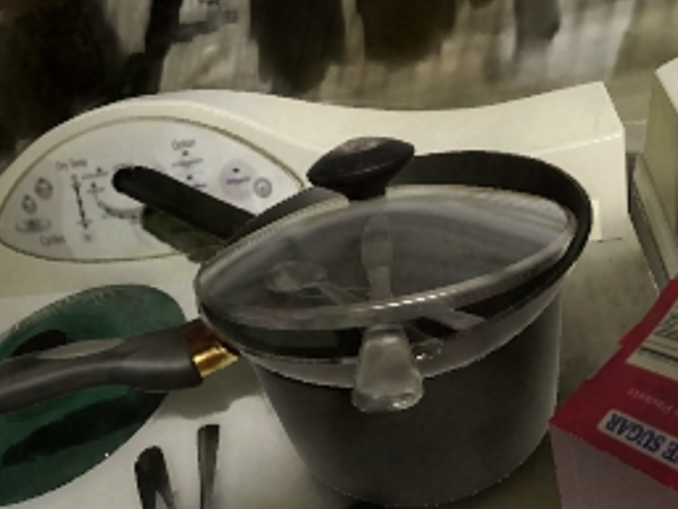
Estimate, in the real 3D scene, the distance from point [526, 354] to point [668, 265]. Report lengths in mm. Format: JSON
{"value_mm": 249}

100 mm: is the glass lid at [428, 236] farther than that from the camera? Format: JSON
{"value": true}

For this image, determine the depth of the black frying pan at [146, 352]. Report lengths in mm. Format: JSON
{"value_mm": 254}

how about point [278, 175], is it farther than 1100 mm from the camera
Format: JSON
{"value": false}

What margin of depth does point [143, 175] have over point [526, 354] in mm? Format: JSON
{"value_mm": 172}

